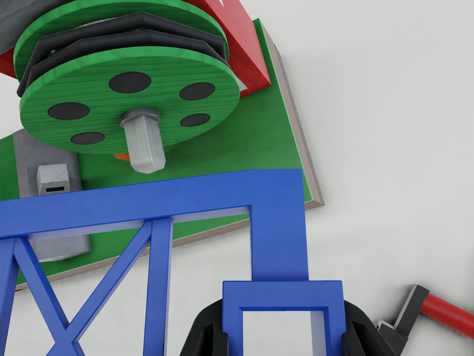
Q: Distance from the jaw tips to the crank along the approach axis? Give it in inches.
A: About 3.2 in, forward only.
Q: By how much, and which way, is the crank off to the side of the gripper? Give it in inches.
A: Close to 4.2 in right.
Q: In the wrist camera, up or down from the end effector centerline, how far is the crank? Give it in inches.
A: You need 3.0 in down.
